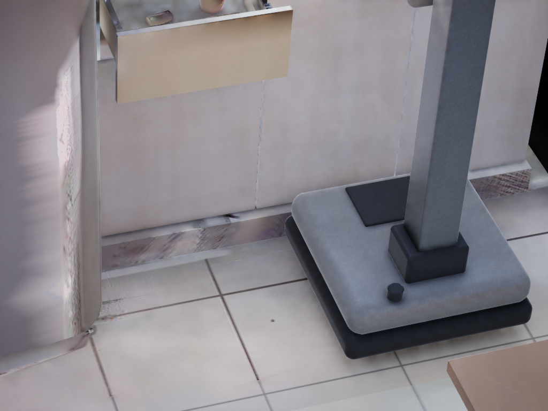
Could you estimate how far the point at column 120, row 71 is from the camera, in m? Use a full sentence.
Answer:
In this image, the depth of the point at column 120, row 71 is roughly 4.06 m.
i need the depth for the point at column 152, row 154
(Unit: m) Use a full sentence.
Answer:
Relative to the camera, the point at column 152, row 154 sits at a depth of 4.48 m.
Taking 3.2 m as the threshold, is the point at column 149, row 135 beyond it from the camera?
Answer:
yes
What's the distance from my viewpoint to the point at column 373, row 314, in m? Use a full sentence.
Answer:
The z-distance from the camera to the point at column 373, row 314 is 4.30 m.
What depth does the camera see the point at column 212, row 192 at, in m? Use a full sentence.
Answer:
Looking through the camera, the point at column 212, row 192 is about 4.63 m away.
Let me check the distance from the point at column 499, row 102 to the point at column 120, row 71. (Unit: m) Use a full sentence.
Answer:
From the point at column 499, row 102 to the point at column 120, row 71 it is 1.15 m.
